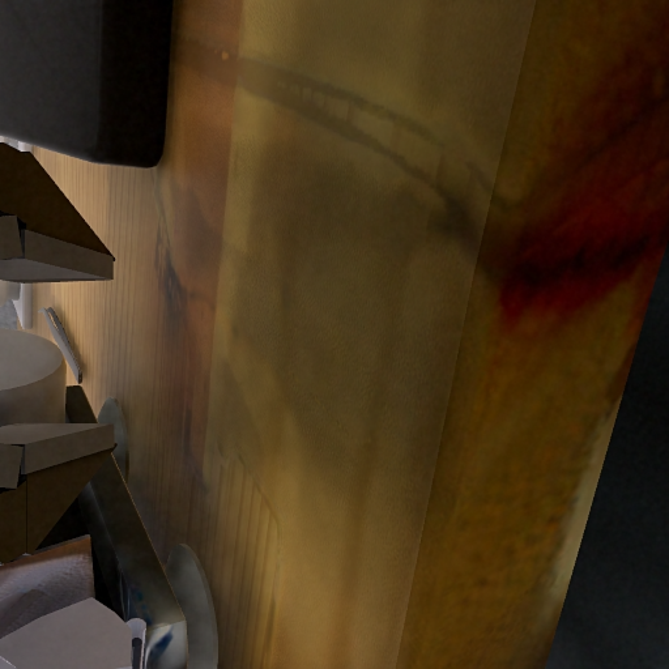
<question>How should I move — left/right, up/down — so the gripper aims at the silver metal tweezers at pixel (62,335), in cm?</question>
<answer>11.3 centimetres to the left / 1.0 centimetres up.</answer>
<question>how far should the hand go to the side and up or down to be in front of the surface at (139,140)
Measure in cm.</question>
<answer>0.8 centimetres to the right / 6.4 centimetres up.</answer>
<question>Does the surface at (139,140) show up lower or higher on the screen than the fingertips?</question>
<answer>Higher.</answer>
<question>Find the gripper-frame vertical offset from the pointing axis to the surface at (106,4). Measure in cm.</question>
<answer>9.6 centimetres up.</answer>
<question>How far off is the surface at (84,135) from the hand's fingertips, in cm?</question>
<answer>7.0 centimetres.</answer>
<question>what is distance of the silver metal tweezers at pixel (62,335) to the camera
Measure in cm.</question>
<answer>35.6 centimetres.</answer>
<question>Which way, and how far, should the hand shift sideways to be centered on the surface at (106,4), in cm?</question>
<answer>0.7 centimetres to the right.</answer>
